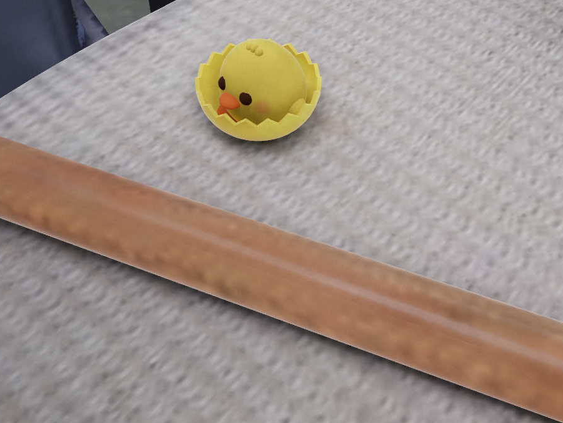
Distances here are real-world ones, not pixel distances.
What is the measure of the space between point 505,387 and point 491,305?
0.022 m

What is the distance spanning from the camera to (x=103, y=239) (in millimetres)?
229

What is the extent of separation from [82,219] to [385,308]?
0.317ft

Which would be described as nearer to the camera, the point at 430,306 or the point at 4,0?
the point at 430,306

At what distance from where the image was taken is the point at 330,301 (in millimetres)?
209

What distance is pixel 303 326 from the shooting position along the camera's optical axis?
0.218 m

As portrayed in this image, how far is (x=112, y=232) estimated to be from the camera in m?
0.227

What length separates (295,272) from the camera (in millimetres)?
212

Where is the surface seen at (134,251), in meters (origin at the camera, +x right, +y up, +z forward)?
(-0.045, -0.012, 0.226)

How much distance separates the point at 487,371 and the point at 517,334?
13mm

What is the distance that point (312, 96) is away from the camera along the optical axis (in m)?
0.281

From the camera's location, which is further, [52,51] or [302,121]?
[52,51]

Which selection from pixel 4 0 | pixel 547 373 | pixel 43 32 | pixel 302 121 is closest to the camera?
pixel 547 373

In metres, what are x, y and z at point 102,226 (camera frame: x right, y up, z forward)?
(-0.055, -0.005, 0.228)

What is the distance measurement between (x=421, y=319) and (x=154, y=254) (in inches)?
3.20

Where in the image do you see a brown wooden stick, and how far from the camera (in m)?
[429,312], 0.203 m

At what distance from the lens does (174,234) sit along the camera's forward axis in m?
0.221

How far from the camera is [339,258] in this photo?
21.4cm
